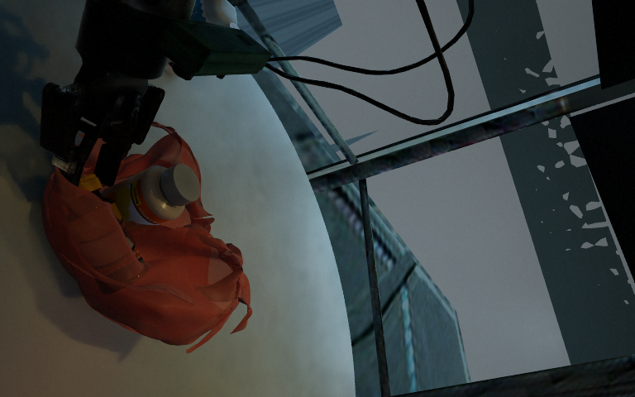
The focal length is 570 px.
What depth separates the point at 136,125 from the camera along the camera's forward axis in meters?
0.53

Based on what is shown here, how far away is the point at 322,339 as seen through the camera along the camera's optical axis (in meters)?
1.03

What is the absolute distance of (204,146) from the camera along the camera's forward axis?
33.11 inches

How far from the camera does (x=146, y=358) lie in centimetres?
59.6

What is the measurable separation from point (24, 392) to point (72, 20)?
408 mm

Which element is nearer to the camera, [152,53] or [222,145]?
[152,53]

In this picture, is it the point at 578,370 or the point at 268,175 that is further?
the point at 578,370

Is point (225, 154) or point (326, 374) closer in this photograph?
point (225, 154)

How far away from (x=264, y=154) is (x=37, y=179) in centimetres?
53.6

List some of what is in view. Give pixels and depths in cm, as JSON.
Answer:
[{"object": "orange plastic bag", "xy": [181, 292], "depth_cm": 53.7}]

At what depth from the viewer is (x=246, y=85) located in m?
1.05

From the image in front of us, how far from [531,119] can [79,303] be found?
167.7 cm

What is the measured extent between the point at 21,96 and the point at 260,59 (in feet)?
0.77

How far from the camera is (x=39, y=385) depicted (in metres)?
0.47

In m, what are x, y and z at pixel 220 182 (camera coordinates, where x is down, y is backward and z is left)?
(-0.024, -0.854, 0.146)

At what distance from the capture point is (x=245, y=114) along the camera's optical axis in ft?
3.32

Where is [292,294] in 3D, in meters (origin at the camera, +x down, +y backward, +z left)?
(0.165, -0.972, 0.043)

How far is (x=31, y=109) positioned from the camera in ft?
1.80
